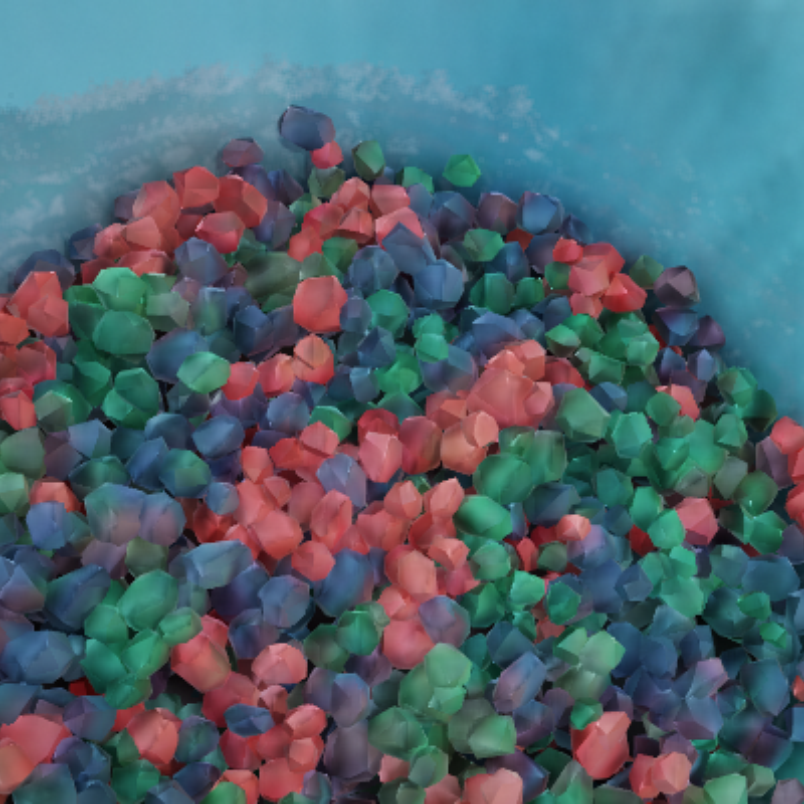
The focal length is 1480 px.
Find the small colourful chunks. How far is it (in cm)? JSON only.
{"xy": [437, 571], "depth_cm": 19.0}
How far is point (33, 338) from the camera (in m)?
0.19
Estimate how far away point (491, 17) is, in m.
0.19
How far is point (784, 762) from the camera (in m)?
0.19
